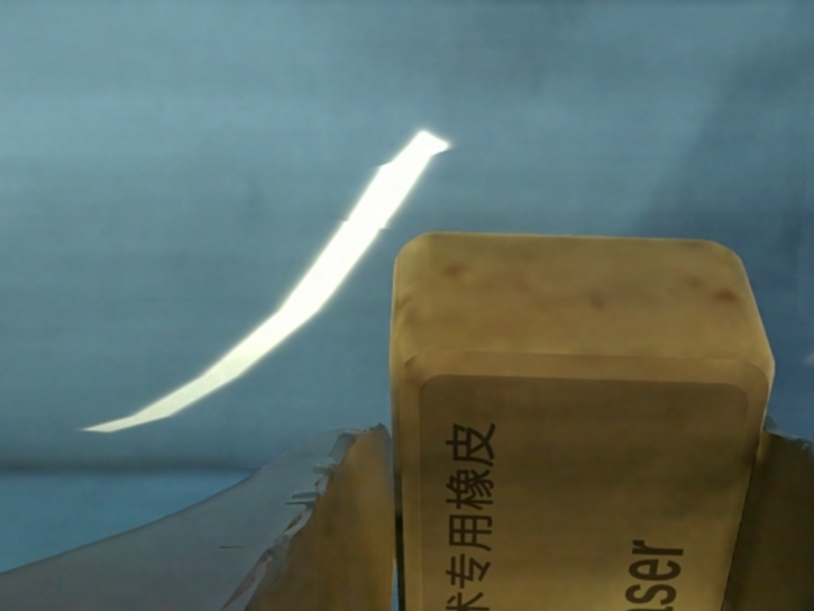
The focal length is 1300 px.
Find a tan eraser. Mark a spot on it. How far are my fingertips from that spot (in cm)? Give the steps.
Where the fingertips would meet: at (556, 384), depth ~ 9.1 cm
Tan eraser: at (511, 422), depth ~ 7.6 cm
Forward = object depth - fingertip depth = 7.6 - 9.1 = -1.5 cm
Right of the fingertips ~ -0.4 cm
Down from the fingertips ~ 0.1 cm
Straight-line distance = sqrt(forward**2 + right**2 + down**2) = sqrt((-1.5)**2 + (-0.4)**2 + 0.1**2) = 1.6 cm
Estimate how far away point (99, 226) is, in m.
0.146
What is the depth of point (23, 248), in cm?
14.7
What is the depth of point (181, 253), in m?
0.147
